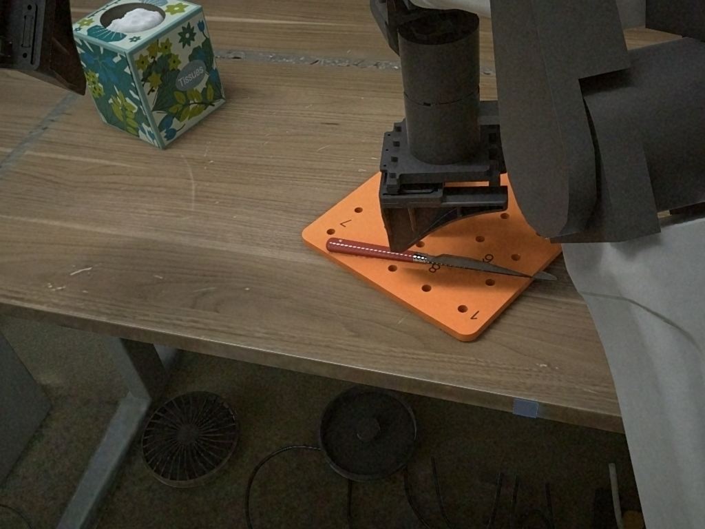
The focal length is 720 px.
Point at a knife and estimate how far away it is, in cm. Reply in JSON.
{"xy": [470, 262], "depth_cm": 65.4}
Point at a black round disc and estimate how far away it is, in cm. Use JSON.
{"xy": [182, 441], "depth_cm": 148.5}
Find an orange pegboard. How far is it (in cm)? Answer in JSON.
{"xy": [458, 297], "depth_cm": 62.8}
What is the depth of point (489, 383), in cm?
57.6
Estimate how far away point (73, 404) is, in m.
1.66
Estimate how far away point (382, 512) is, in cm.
140.6
